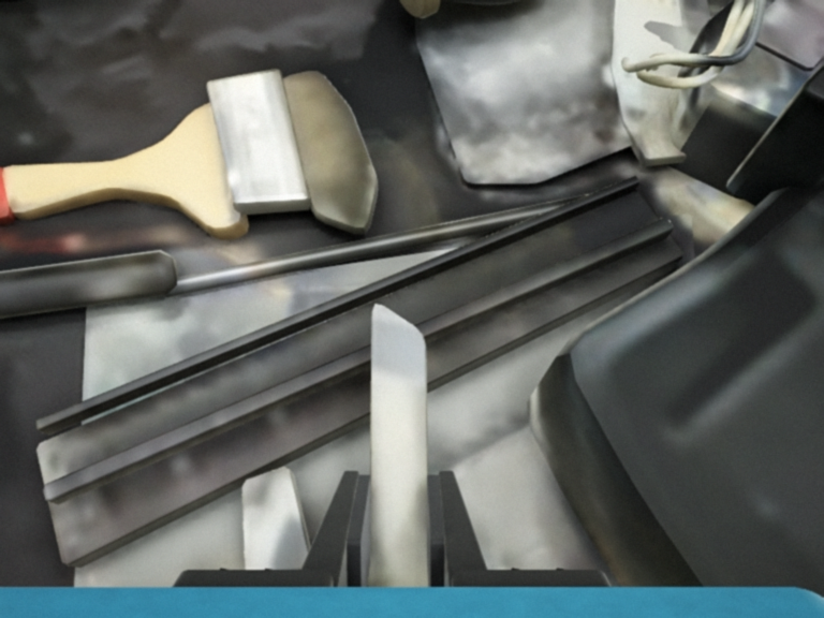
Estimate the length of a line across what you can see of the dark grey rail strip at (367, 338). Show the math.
True size: about 23.8 cm
Edge pixels: (46, 500), (646, 199)
Apparent size = sqrt((646 - 46)^2 + (500 - 199)^2) = 671 px
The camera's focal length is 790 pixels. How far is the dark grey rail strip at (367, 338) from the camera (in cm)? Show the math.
Depth = focal length * true size / apparent size = 790 * 23.8 / 671 = 28.0 cm
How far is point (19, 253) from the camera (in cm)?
31.4
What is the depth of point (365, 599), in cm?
12.0
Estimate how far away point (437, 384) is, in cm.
29.0
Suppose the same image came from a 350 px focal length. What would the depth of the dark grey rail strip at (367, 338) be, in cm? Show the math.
Depth = focal length * true size / apparent size = 350 * 23.8 / 671 = 12.4 cm
